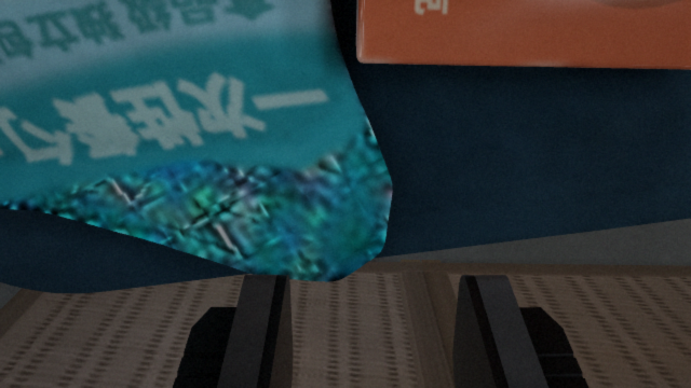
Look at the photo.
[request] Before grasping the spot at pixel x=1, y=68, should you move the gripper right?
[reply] Nope.
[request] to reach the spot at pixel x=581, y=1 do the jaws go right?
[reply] Yep.
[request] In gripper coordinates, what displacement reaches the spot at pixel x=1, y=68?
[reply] Left by 76 millimeters, up by 27 millimeters and forward by 55 millimeters.
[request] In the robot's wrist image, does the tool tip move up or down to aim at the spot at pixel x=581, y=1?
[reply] Up.
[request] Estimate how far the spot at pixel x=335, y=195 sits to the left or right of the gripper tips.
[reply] Left by 7 millimeters.
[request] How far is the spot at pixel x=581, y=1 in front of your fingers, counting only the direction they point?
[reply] About 46 millimeters.
